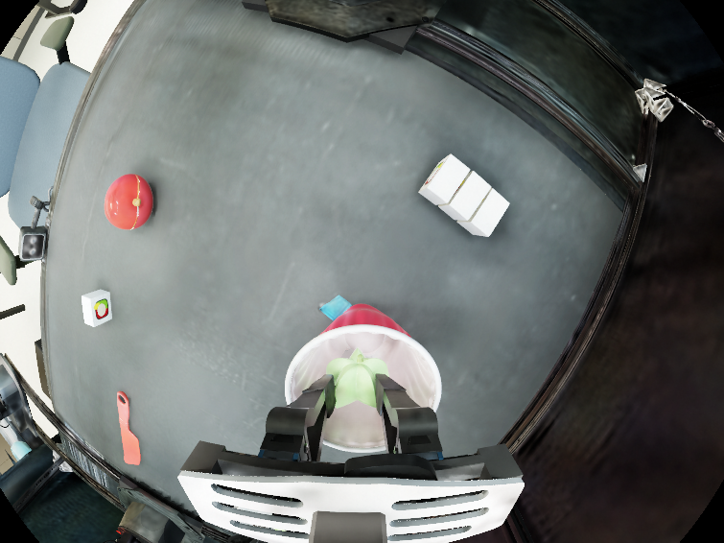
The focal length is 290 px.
Which lies at the greater depth: the white block near <473, 182> or the spot at pixel <348, 272>? Use a full sentence.
Looking at the white block near <473, 182> and the spot at pixel <348, 272>, the one further back is the spot at pixel <348, 272>.

Which of the spot at pixel <173, 413> or the red toy apple near <128, 214> is the shorter distance from the camera? Use a full sentence.
Between the spot at pixel <173, 413> and the red toy apple near <128, 214>, the lens is nearest to the red toy apple near <128, 214>.

Range to the spot at pixel <628, 336>? Use a full sentence.
From the viewpoint of this photo, the spot at pixel <628, 336> is 218 mm away.

Depth check: which is nearer the camera, the spot at pixel <415, 10> or the spot at pixel <183, 334>? Use a full sentence.
Comparing the spot at pixel <415, 10> with the spot at pixel <183, 334>, the nearer to the camera is the spot at pixel <415, 10>.

